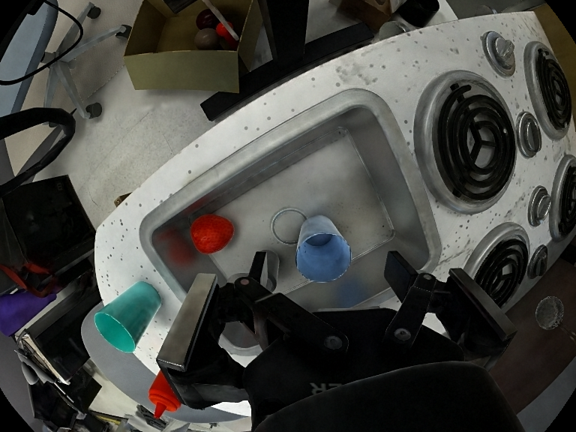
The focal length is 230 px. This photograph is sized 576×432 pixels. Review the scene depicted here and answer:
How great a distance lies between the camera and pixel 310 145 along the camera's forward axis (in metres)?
0.228

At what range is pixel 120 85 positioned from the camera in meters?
0.632

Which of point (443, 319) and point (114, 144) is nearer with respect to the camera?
point (443, 319)

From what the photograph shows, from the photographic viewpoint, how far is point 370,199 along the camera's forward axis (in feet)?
0.793

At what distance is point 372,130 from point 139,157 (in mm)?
834

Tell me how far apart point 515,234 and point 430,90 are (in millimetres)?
187

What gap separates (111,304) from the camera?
5.96 inches

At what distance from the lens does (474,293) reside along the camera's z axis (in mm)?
82

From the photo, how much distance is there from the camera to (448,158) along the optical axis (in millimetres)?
146

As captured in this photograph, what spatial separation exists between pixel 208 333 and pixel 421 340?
0.267 ft

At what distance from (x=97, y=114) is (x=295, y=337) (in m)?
1.040

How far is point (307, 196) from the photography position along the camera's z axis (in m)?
0.243

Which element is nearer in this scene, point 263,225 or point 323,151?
point 323,151

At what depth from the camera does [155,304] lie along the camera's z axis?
19.4 cm

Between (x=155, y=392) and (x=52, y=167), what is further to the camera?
(x=52, y=167)

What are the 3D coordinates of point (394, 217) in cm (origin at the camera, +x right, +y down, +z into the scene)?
(11.4, 0.1, 23.1)

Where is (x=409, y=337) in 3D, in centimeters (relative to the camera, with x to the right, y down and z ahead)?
(4.2, 4.2, 6.4)

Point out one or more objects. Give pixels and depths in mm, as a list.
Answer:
- turquoise cup (139, 297): 179 mm
- blue cup (316, 246): 255 mm
- red rounded fruit (211, 229): 222 mm
- hob knob (541, 206): 158 mm
